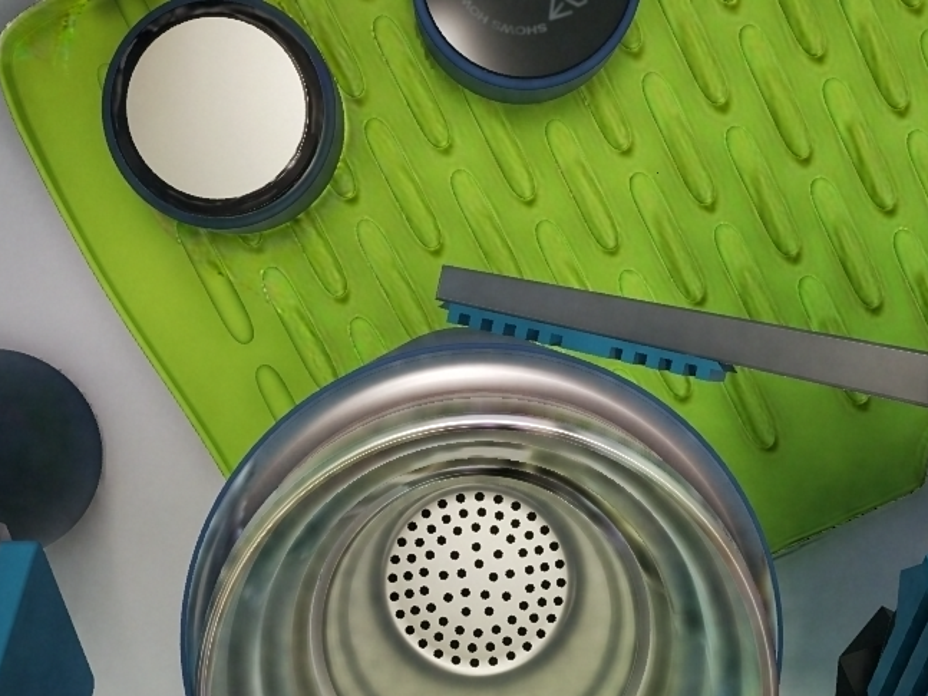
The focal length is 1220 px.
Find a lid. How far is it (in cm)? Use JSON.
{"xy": [243, 93], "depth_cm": 32.7}
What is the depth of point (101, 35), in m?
0.360
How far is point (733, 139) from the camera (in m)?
0.360
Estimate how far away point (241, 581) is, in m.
0.111
